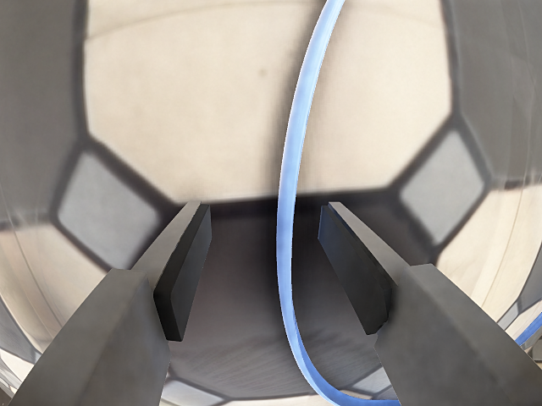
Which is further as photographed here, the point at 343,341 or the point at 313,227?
the point at 343,341

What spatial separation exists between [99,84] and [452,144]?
0.146m

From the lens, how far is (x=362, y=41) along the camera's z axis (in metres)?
0.073

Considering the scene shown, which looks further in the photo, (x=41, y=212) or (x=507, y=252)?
(x=507, y=252)

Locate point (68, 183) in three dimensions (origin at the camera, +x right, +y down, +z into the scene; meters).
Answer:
(-0.086, -0.008, 0.082)

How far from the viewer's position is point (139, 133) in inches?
3.11

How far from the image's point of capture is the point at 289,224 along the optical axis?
7.3 cm

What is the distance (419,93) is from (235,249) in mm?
96

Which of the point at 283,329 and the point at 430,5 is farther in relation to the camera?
the point at 283,329

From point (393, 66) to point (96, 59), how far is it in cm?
11.2

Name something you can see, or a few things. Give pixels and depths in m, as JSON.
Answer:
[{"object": "blue ring", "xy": [306, 81], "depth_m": 0.062}]

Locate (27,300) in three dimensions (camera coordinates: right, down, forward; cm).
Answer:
(-16.6, 6.7, 10.4)

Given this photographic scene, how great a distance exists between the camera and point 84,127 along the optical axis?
2.97 inches

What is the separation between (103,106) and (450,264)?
7.08 inches

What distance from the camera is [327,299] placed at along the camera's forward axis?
0.110 metres

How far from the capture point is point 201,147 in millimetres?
83

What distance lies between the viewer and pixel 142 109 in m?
0.076

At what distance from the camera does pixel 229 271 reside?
0.101 m
